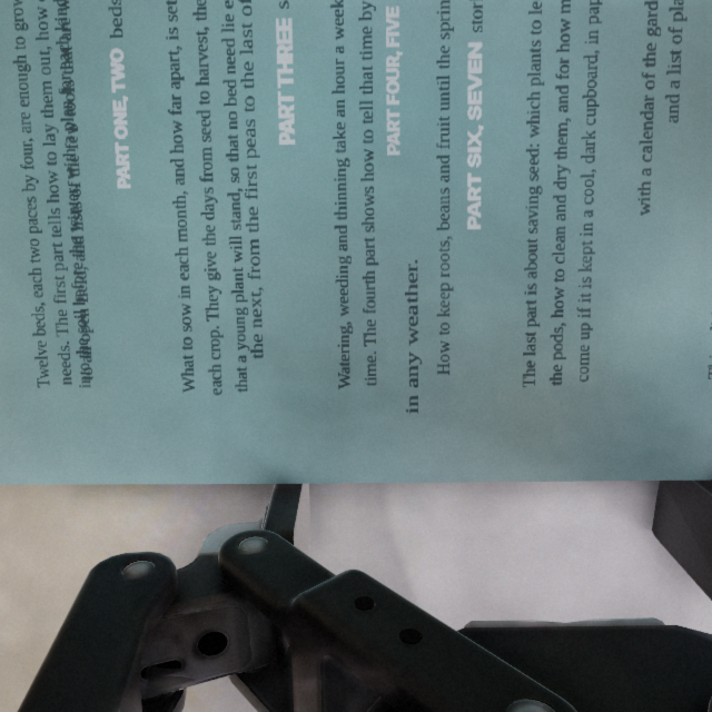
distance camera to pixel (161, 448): 0.14 m
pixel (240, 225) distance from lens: 0.13 m
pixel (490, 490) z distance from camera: 0.17 m
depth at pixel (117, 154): 0.13 m
